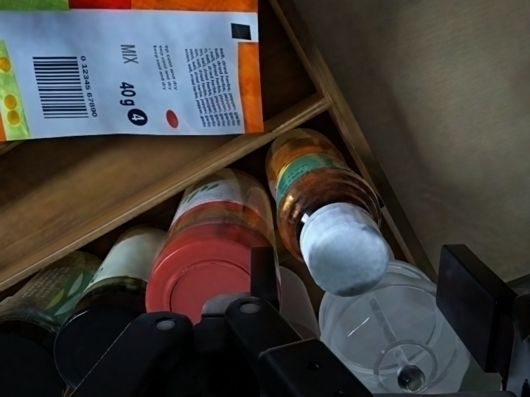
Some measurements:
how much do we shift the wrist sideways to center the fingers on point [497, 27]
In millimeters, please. 113 mm to the right
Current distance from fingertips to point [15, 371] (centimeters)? 16 cm
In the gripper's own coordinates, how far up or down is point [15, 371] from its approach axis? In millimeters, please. 70 mm down
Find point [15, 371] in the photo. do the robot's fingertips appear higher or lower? higher
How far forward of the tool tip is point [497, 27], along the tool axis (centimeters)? 17 cm
